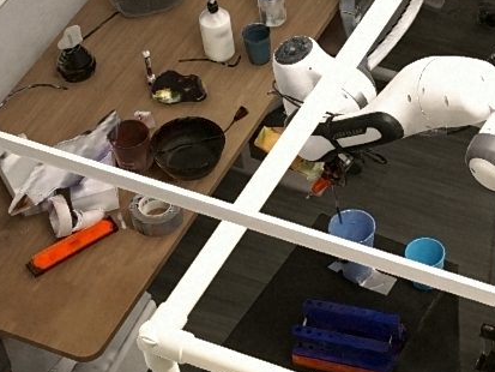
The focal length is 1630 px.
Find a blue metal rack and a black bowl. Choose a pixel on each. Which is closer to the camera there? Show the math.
Blue metal rack: at (345, 351), depth: about 308.6 cm
Black bowl: at (185, 153), depth: about 383.0 cm
Comparison: 308.6 < 383.0
Closer to the camera: blue metal rack
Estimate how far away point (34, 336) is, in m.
3.498
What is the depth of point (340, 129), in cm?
262.2
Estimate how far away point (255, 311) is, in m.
3.202
